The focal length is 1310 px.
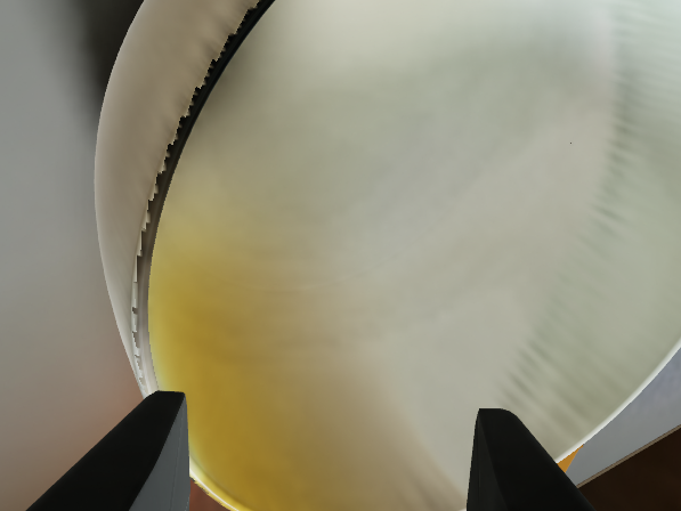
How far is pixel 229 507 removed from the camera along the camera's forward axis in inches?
7.02

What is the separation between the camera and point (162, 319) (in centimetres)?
19.7

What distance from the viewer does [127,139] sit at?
156 mm

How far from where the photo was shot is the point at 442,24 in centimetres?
21.5

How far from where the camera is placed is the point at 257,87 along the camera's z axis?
202mm

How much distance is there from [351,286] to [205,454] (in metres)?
0.06

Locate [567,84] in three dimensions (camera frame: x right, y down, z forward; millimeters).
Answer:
(38, -29, 225)

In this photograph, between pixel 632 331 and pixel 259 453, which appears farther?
pixel 632 331

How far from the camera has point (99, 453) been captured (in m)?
0.10

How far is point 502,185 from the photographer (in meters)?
0.23

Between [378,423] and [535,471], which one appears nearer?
[535,471]

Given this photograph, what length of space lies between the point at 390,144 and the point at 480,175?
0.02 m

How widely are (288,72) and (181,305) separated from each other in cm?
4.0

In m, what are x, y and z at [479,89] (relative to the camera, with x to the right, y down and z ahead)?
(0.024, -0.028, 0.225)

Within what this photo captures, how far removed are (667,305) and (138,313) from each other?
0.10 m

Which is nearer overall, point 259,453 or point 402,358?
point 259,453

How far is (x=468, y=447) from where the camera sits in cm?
21.5

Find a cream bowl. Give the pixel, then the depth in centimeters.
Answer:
(519, 137), 23.0 centimeters
